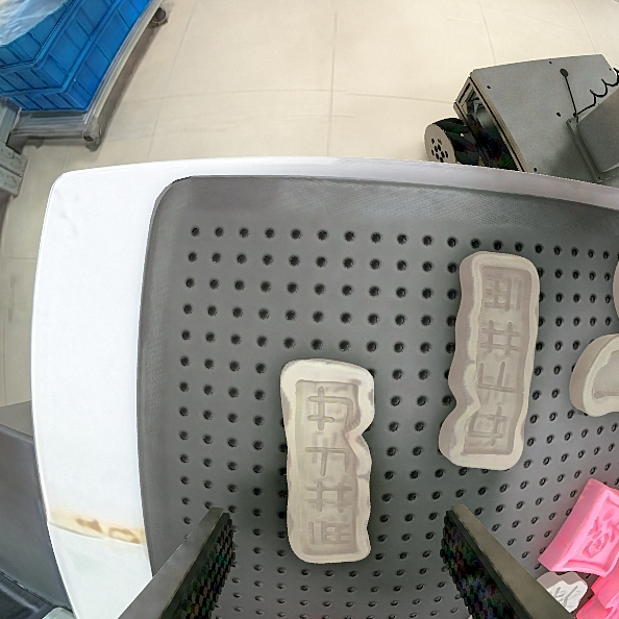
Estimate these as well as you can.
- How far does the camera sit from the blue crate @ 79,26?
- 733 millimetres.
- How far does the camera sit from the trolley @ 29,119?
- 977 millimetres.
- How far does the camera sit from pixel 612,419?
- 158 millimetres.
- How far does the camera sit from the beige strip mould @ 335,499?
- 158 millimetres.
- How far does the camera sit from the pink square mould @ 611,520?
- 144 millimetres.
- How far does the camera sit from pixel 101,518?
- 177 millimetres.
